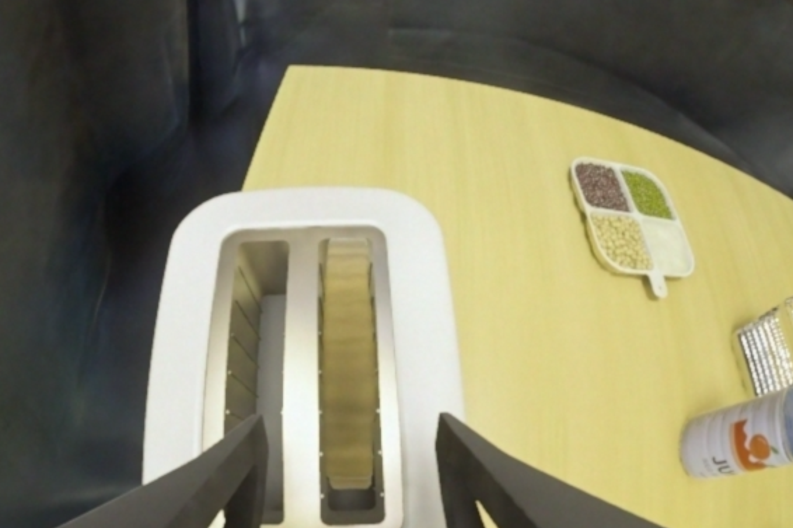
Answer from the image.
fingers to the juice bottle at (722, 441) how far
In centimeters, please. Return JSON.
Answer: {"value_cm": 36.3}
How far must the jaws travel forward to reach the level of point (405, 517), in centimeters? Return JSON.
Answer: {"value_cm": 0.7}
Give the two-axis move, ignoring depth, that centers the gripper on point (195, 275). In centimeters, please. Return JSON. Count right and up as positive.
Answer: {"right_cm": -7.3, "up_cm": 2.0}
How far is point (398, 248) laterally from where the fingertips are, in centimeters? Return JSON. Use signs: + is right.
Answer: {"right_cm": 2.3}
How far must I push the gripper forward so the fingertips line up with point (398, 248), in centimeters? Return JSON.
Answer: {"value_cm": 9.3}
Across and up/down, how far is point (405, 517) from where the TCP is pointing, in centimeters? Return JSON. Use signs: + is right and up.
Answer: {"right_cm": 2.0, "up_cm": -5.3}
